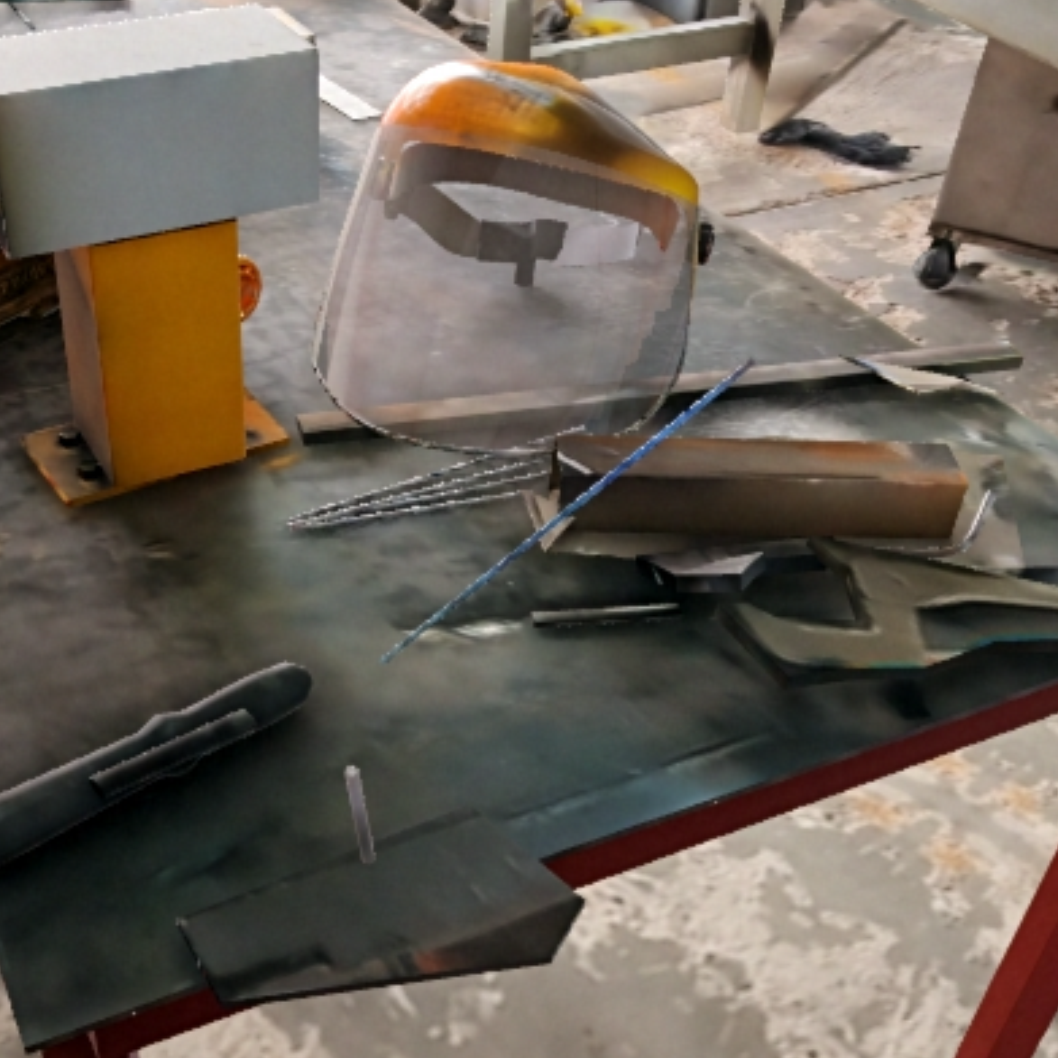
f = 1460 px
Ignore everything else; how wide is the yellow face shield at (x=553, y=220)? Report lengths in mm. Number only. 273
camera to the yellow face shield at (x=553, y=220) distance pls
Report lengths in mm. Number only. 1033
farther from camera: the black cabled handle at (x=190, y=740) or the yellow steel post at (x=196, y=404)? yellow steel post
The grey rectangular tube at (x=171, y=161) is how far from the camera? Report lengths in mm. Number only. 893
